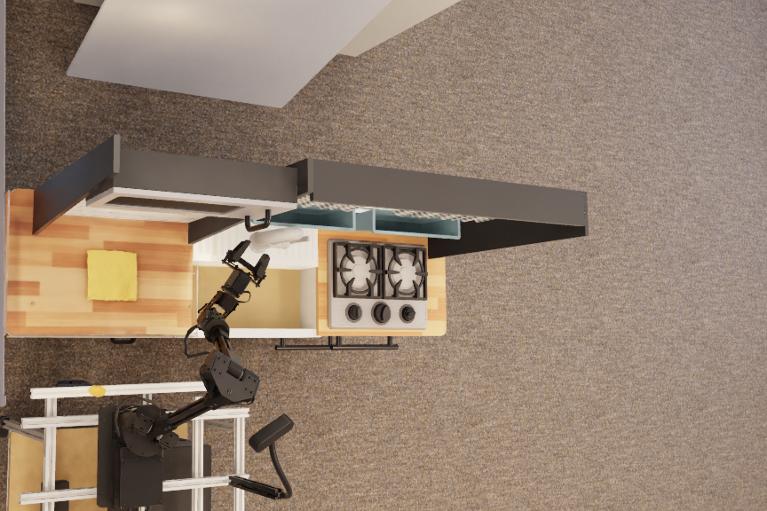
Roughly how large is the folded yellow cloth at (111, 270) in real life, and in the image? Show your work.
Physical size ≈ 10.2 cm
Endpoints: (111, 251), (111, 300)
Size in pixels = 300 − 251 = 49 px
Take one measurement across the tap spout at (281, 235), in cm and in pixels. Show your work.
Physical size ≈ 10.2 cm
Endpoints: (254, 240), (303, 232)
Size in pixels = √((303 − 254)² + (240 − 232)²) = 50 px
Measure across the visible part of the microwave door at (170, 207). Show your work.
Physical size ≈ 32.9 cm
Endpoints: (87, 200), (270, 217)
Size in pixels = √((270 − 87)² + (217 − 200)²) = 184 px
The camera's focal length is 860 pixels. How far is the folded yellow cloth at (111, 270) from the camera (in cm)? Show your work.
Depth = focal length × physical size ÷ size in pixels = 860 × 10.2 ÷ 49 = 179.0 cm
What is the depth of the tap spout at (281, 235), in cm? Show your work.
Depth = focal length × physical size ÷ size in pixels = 860 × 10.2 ÷ 50 = 175.4 cm
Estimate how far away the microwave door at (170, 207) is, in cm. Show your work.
Depth = focal length × physical size ÷ size in pixels = 860 × 32.9 ÷ 184 = 153.8 cm
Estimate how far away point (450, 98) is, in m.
2.988
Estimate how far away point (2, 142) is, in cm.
146.0
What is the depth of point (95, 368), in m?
2.276
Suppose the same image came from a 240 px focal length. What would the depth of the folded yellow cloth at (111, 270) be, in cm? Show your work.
Depth = focal length × physical size ÷ size in pixels = 240 × 10.2 ÷ 49 = 50.0 cm
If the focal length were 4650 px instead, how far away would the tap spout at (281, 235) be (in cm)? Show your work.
Depth = focal length × physical size ÷ size in pixels = 4650 × 10.2 ÷ 50 = 948.6 cm
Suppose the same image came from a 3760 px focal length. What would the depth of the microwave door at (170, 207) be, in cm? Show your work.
Depth = focal length × physical size ÷ size in pixels = 3760 × 32.9 ÷ 184 = 672.3 cm
